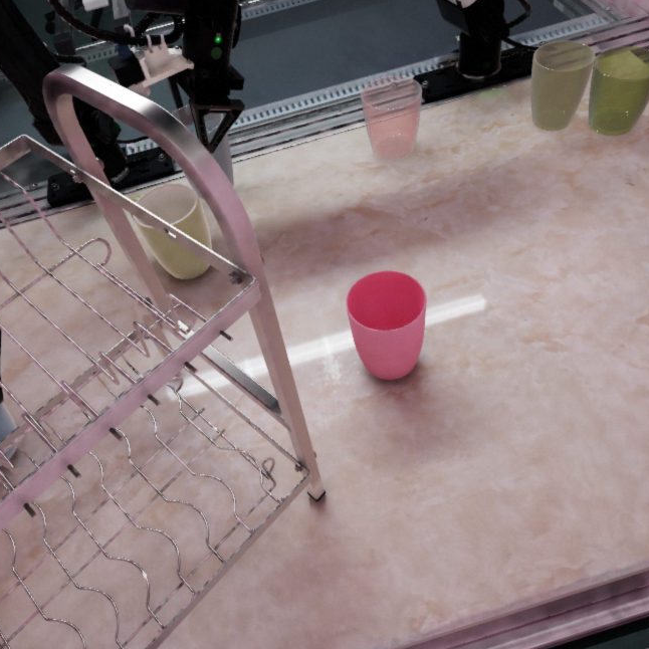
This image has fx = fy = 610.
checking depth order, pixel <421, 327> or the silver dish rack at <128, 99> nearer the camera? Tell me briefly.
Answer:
Going with the silver dish rack at <128, 99>.
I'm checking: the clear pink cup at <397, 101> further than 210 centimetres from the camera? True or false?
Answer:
False
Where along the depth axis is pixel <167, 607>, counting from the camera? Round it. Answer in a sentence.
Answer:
That's 54 centimetres.
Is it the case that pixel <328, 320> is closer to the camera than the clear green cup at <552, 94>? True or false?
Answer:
True
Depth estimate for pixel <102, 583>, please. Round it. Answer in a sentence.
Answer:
It's about 56 centimetres away.
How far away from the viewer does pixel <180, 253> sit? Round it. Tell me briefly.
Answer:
Around 74 centimetres.
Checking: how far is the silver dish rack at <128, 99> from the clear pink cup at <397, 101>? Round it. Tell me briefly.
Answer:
About 67 centimetres.
